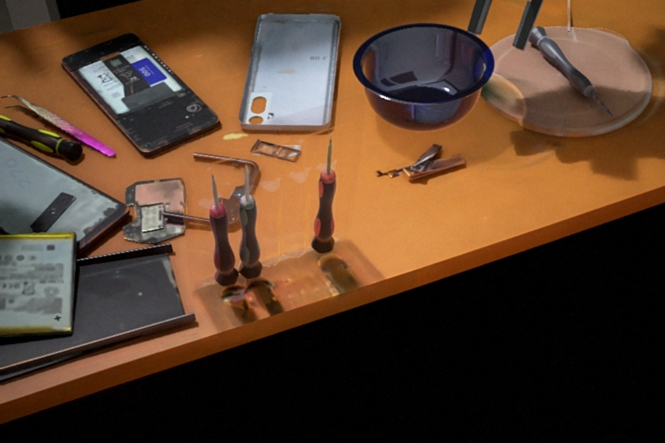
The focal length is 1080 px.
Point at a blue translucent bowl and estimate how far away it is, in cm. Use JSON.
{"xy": [393, 72], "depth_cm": 97.1}
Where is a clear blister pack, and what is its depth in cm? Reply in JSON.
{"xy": [283, 190], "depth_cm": 74.5}
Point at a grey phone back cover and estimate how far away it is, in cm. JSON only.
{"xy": [302, 63], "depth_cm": 100.1}
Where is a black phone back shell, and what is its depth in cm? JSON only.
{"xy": [149, 287], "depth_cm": 80.8}
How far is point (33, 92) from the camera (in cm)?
97.2
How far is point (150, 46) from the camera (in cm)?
102.0
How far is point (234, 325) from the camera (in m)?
0.79
